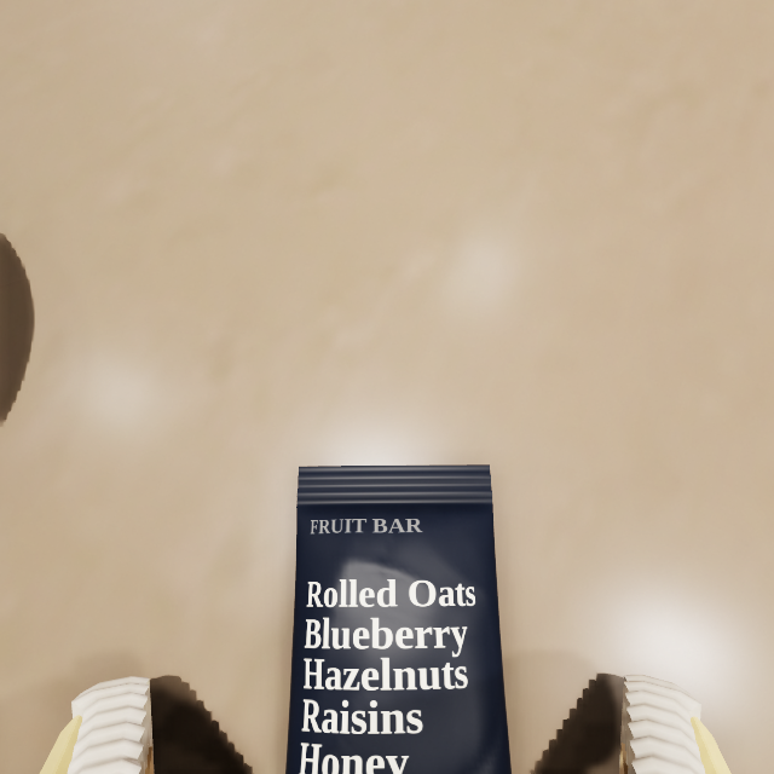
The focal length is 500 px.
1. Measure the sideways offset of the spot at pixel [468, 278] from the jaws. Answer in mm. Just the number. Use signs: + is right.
+32
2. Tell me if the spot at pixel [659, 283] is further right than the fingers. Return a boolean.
True
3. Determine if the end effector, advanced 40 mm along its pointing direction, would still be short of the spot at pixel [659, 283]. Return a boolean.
True
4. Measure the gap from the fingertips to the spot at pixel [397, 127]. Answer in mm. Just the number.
218
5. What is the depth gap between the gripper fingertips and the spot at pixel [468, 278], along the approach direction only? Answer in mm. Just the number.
70
